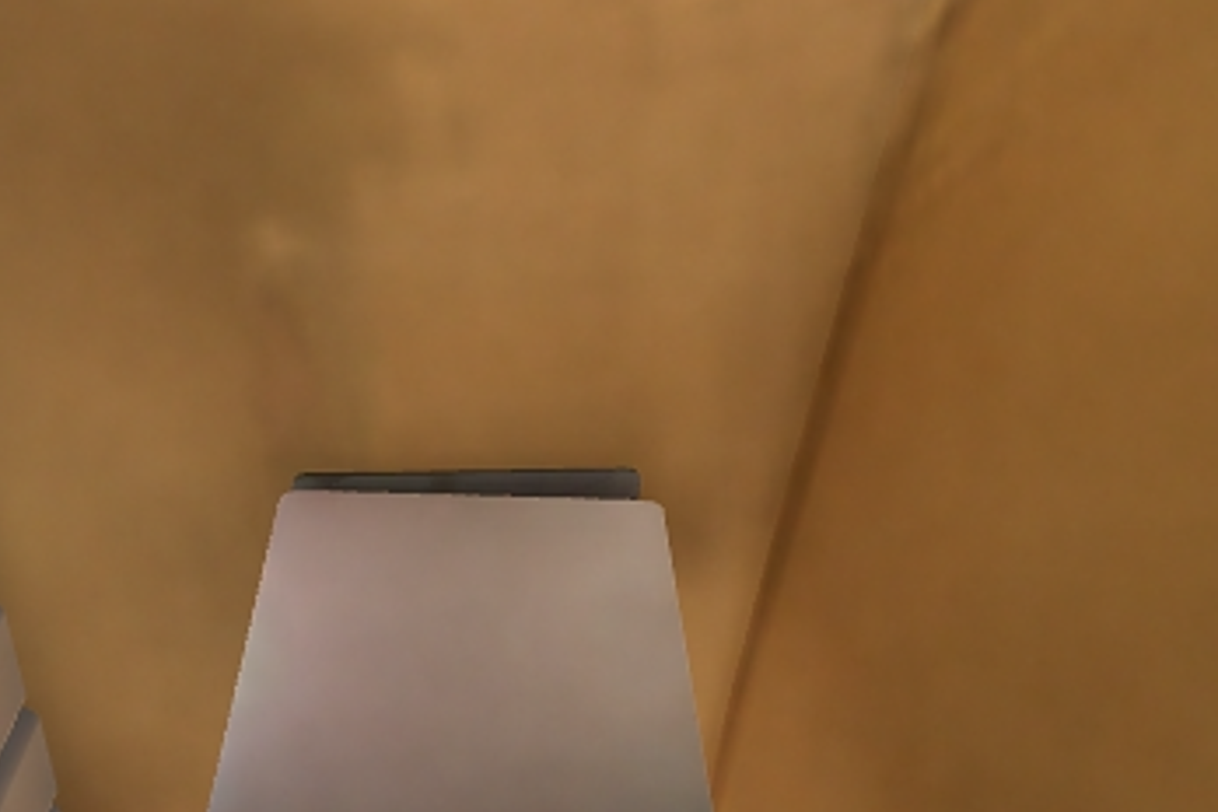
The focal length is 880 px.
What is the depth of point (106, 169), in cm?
10.3
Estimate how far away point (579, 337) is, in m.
0.119
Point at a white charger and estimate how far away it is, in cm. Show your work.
Location: (386, 715)
Edge pixels: (213, 793), (713, 807)
Size in the image = √((713 − 213)² + (807 − 793)²) = 500 px
Real size ≈ 5.2 cm
Depth = focal length × real size ÷ size in the image = 880 × 5.2 ÷ 500 = 9.2 cm
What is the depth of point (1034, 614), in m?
0.083
